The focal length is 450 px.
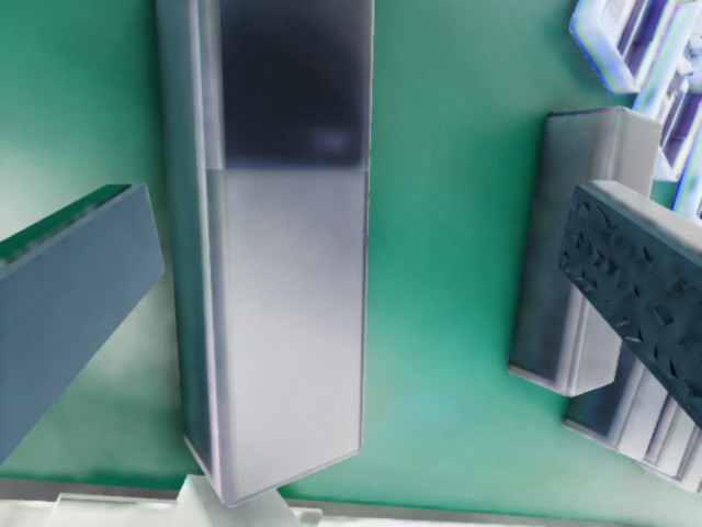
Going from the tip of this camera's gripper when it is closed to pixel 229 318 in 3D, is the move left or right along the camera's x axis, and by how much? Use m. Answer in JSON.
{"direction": "left", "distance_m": 0.035}

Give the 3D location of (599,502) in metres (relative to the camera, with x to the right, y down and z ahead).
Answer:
(0.233, 0.224, 0.426)

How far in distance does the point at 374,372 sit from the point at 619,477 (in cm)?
36.7

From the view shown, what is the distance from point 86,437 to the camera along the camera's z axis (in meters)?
0.152

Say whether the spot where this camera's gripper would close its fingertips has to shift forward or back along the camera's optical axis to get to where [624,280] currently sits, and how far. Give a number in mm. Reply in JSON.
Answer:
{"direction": "back", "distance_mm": 23}

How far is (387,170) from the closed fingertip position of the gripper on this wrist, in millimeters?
118

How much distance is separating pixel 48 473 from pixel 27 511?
0.52 inches

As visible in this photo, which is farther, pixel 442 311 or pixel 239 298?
pixel 442 311

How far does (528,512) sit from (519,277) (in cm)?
19.4

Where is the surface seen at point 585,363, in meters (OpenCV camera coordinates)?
(0.135, 0.058, 0.260)

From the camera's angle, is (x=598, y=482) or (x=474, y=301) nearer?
(x=474, y=301)

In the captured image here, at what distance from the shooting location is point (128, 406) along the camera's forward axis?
0.520ft

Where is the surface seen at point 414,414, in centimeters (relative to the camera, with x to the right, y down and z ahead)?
(3.5, 8.3, 24.8)

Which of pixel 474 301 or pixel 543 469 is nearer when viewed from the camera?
pixel 474 301

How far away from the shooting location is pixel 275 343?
0.137m

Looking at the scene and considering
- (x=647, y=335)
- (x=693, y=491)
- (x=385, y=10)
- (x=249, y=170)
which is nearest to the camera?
(x=647, y=335)

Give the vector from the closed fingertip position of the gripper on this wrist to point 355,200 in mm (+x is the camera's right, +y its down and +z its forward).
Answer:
(0, -13, 50)

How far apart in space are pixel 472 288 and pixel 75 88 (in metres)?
0.206

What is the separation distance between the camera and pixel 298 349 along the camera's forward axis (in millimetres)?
143

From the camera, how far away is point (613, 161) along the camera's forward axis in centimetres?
24.1

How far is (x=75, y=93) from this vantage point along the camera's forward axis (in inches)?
5.26

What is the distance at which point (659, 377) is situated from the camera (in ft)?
0.213

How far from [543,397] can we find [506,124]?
0.651 feet

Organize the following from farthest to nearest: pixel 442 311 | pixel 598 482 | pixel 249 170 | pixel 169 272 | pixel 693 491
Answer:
1. pixel 693 491
2. pixel 598 482
3. pixel 442 311
4. pixel 169 272
5. pixel 249 170

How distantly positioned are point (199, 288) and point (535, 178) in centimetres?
21.9

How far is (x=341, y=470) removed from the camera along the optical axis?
22.4 cm

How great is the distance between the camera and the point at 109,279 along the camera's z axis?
78mm
